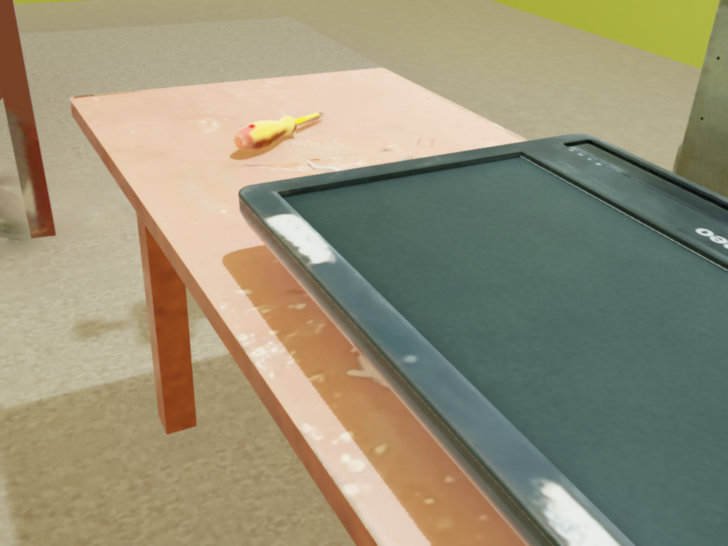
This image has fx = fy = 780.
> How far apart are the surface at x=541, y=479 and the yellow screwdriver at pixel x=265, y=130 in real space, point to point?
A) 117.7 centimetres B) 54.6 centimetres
B
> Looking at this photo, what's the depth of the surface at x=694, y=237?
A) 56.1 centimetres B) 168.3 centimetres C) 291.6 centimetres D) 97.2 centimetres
A
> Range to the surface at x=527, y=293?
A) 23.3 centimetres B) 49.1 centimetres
B
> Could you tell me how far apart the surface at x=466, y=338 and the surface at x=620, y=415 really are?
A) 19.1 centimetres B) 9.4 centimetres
B
